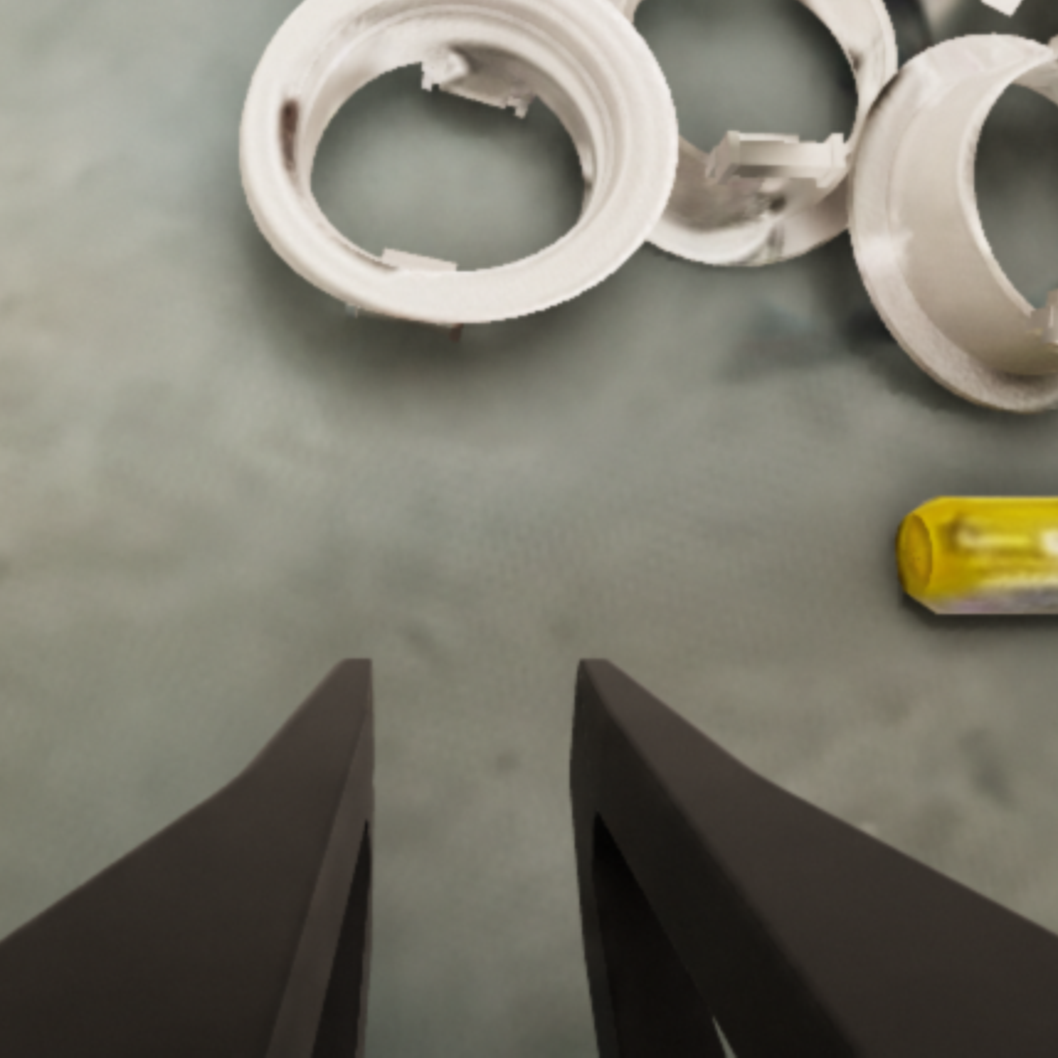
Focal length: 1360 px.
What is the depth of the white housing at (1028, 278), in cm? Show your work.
Actual size ≈ 6.1 cm
Edges: (1025, 39), (1031, 414)
Size in the image = sqrt((1031 - 1025)^2 + (414 - 39)^2) = 375 px
Distance = focal length * actual size / size in the image = 1360 * 6.1 / 375 = 22.1 cm
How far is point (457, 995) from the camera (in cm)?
20.2
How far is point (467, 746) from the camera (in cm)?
20.9
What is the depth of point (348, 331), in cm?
22.0
